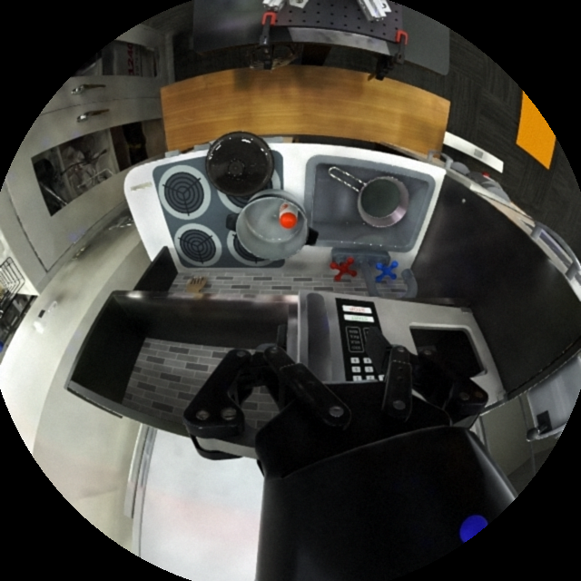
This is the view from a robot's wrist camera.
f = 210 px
Q1. So how far away from us is the black pot lid at (235, 162) in this picture in millimetres? Digits only.
A1. 287

Q2. distance camera the toy salt shaker at (290, 216)
Give it in millimetres. Digits only.
A2. 328

Q3. i need the depth for the pan at (374, 206)
Give it in millimetres. Digits only.
A3. 428

Q4. Depth order question: does the spot at pixel (471, 266) come after the grey pot at (260, 231) going away from the camera?
A4. No

Q5. Does the camera see the spot at pixel (358, 307) at a greater distance than the spot at pixel (462, 224)?
A5. No

Q6. Estimate the camera's range to the spot at pixel (161, 308). Give it in millimetres. Digits only.
A6. 281

